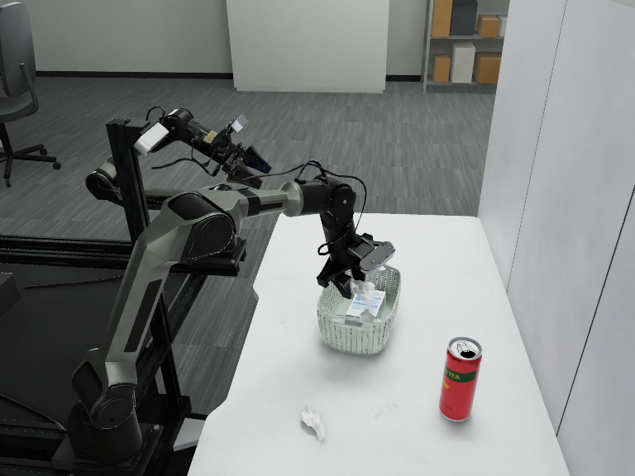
To fit around the red drink can located at (470, 359), the fingers should spread 0.055 m.
Checking the larger white crumpled paper located at (361, 290) against the red drink can located at (470, 359), the one with less depth is the red drink can.
